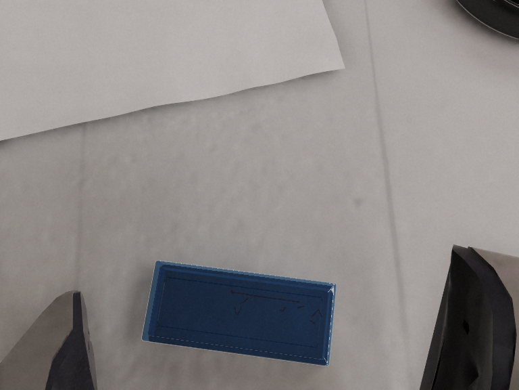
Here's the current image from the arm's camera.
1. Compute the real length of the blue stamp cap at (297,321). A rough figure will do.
Around 5 cm.
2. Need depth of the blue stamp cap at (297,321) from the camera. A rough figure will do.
Around 14 cm.
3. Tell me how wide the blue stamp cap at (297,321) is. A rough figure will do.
Around 2 cm.
